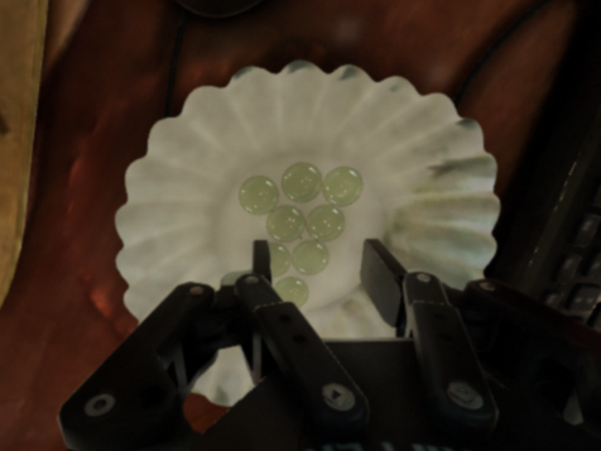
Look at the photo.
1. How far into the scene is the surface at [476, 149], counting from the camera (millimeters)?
147mm
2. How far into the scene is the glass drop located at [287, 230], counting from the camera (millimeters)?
176mm
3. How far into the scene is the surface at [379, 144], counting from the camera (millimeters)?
169mm
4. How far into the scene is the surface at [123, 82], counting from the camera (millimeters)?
155mm
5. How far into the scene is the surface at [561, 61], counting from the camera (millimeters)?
181mm
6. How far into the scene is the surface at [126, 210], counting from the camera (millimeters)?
129mm
